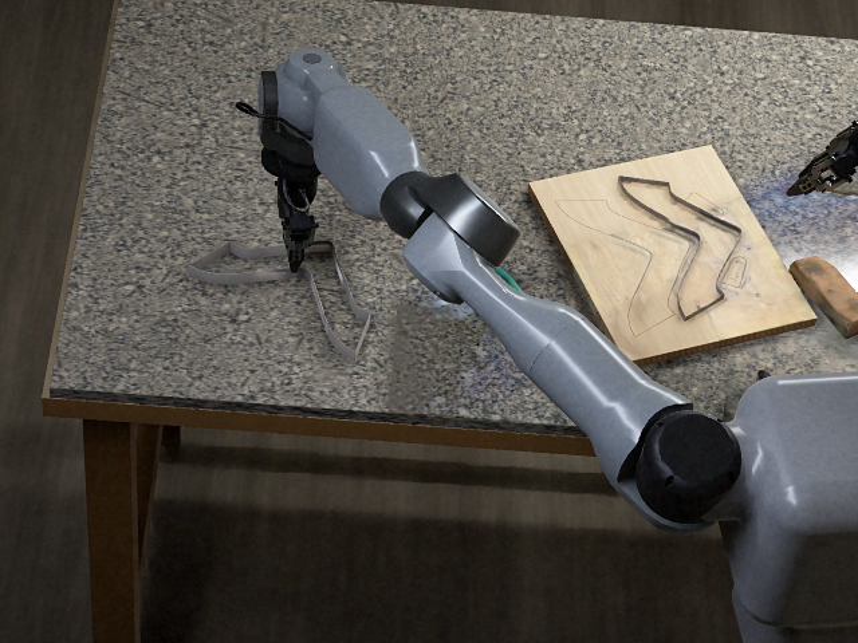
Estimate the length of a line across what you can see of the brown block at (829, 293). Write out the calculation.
Physical size ≈ 5.1 cm
Edge pixels: (816, 305), (846, 280)
Apparent size = √((846 - 816)² + (305 - 280)²) = 39 px
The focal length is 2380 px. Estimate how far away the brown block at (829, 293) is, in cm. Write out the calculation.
Distance = focal length × physical size / apparent size = 2380 × 5.1 / 39 = 311.2 cm
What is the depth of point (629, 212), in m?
3.14
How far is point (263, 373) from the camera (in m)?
2.92
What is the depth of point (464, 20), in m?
3.39
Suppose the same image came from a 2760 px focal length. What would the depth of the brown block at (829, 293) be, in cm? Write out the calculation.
Distance = focal length × physical size / apparent size = 2760 × 5.1 / 39 = 360.9 cm
